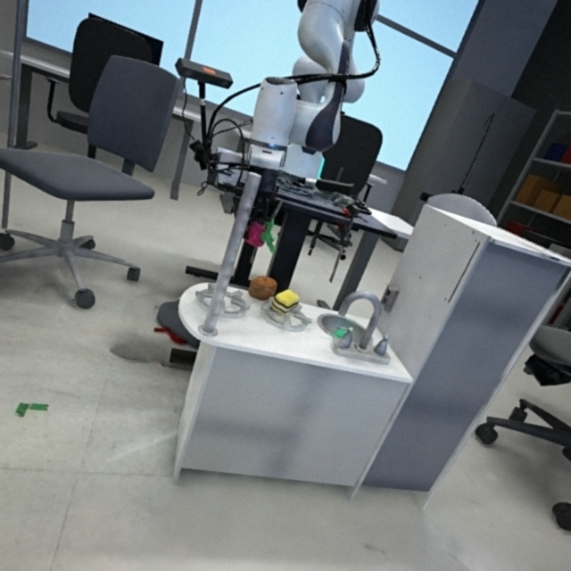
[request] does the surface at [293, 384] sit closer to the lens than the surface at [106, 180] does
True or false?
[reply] True
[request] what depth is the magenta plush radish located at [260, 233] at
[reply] Approximately 37 inches
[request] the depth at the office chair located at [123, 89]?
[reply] Approximately 69 inches
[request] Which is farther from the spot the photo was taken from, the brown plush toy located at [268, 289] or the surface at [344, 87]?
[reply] The brown plush toy located at [268, 289]
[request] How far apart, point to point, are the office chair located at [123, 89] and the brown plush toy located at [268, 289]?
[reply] Approximately 51 inches
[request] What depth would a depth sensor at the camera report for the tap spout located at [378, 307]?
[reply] Approximately 37 inches
